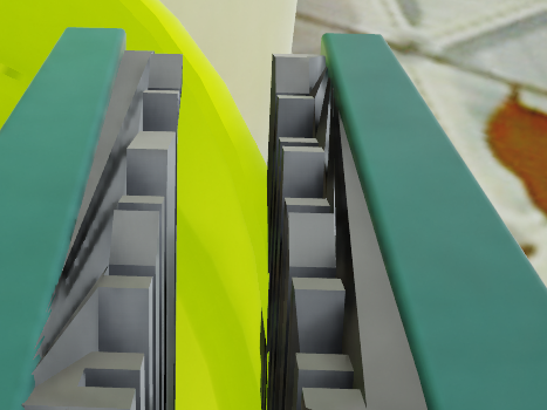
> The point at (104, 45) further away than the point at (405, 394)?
Yes.
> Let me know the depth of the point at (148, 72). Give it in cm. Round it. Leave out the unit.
7
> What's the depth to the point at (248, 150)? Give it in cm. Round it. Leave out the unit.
8
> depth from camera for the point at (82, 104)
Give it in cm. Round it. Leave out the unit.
6
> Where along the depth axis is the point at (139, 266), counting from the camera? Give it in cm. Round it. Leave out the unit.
5
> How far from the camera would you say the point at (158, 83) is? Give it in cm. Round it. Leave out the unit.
7
